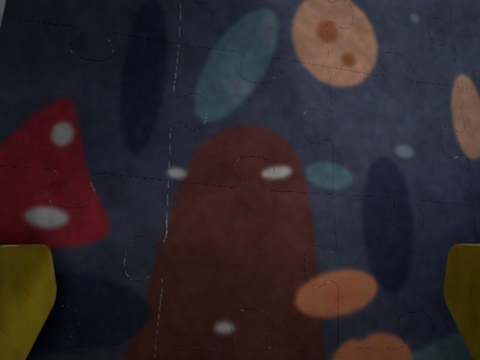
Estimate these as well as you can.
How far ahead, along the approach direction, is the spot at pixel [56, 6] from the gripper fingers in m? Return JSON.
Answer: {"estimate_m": 0.049}
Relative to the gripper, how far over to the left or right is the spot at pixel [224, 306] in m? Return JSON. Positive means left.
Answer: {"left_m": 0.007}
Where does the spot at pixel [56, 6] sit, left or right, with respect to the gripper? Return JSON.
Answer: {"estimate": "left"}
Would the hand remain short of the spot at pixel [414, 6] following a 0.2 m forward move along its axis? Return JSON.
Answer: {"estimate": false}
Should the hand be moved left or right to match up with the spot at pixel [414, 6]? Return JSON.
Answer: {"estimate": "right"}
